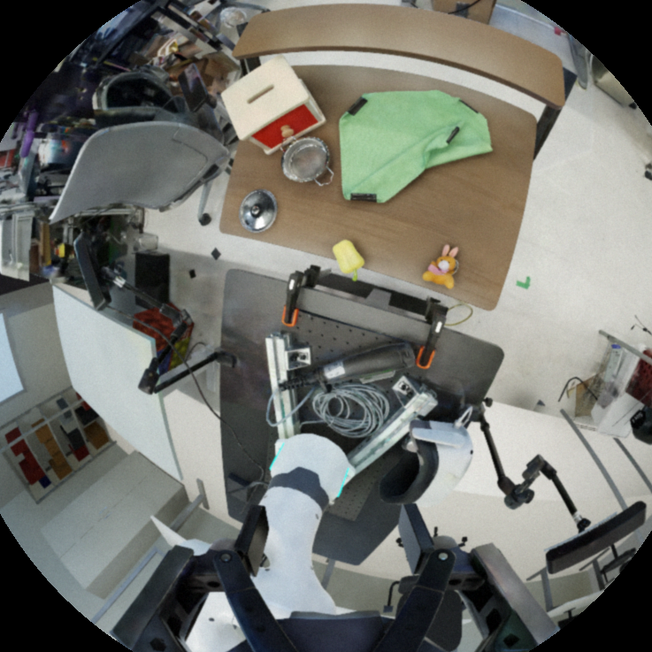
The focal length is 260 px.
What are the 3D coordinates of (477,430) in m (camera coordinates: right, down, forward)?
(0.865, 0.598, 1.241)

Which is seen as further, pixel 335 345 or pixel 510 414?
pixel 510 414

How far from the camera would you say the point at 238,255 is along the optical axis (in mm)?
1356

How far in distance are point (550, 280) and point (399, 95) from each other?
1.122 m

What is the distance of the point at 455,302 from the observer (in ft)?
3.633

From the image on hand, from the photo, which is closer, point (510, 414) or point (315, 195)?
point (315, 195)

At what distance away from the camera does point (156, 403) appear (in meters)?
0.808

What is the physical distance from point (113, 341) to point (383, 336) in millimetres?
1012

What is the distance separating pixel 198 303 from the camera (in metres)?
1.533

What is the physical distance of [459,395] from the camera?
46.5cm

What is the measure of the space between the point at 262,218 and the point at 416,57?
0.443m

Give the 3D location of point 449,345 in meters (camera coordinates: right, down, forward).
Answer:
(0.230, 0.036, 0.447)

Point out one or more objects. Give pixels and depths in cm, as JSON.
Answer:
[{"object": "green cloth", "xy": [399, 153], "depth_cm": 40.5}, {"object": "black cylinder", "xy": [366, 369], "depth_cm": 44.1}, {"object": "silver pot lid", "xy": [264, 210], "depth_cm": 51.1}, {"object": "grey chair", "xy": [134, 156], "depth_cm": 49.6}, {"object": "silver metal pot", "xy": [310, 152], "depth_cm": 45.2}, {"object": "wooden box", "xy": [256, 115], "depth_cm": 35.3}]

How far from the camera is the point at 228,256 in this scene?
4.511 ft

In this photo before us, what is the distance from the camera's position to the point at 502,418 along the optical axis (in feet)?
3.863

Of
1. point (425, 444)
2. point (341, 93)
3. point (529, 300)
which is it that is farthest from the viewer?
point (529, 300)

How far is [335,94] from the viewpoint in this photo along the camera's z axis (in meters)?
0.398

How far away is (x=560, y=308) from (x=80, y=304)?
2335 millimetres
